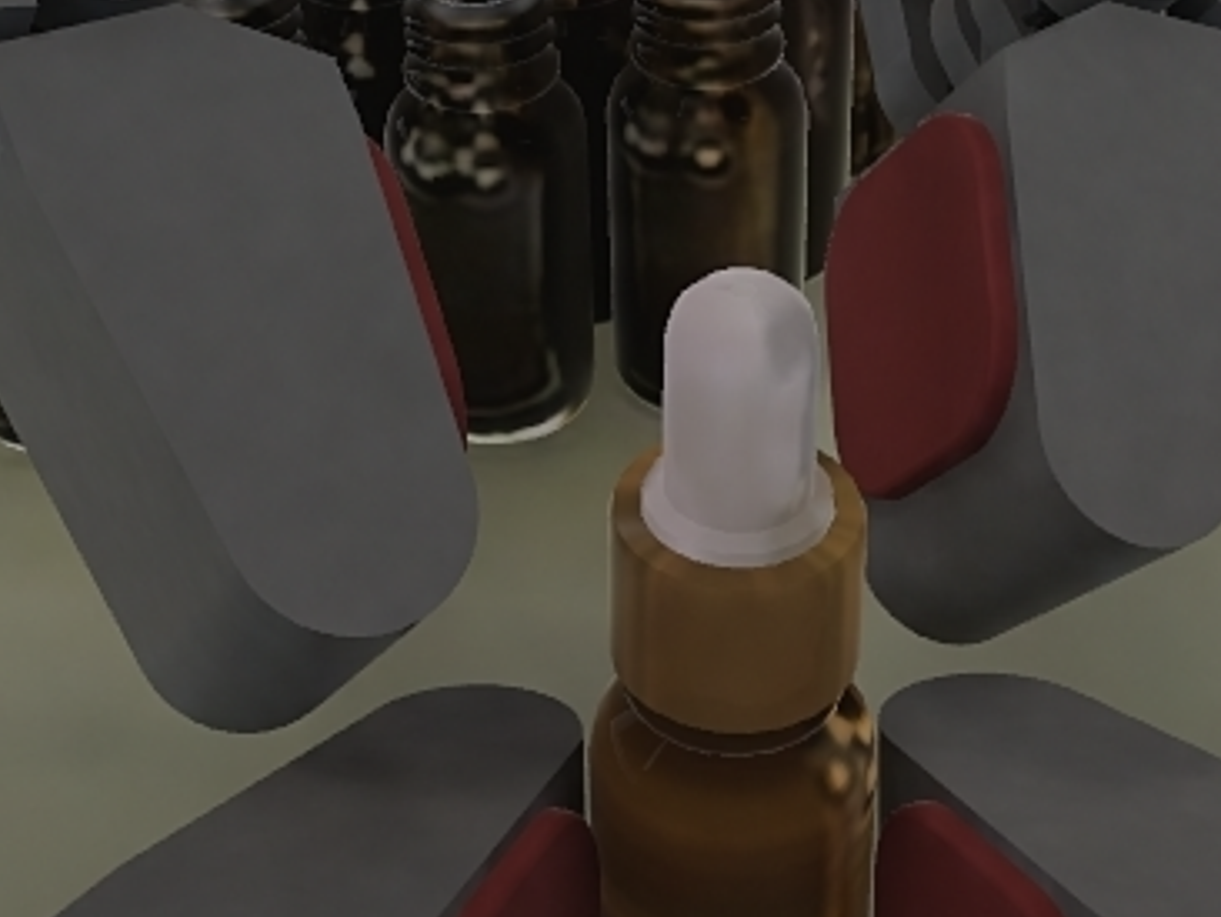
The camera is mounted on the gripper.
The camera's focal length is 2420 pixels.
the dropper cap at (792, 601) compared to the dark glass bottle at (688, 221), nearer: The dropper cap
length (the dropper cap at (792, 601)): 3.7cm
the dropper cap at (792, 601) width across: 1.9cm
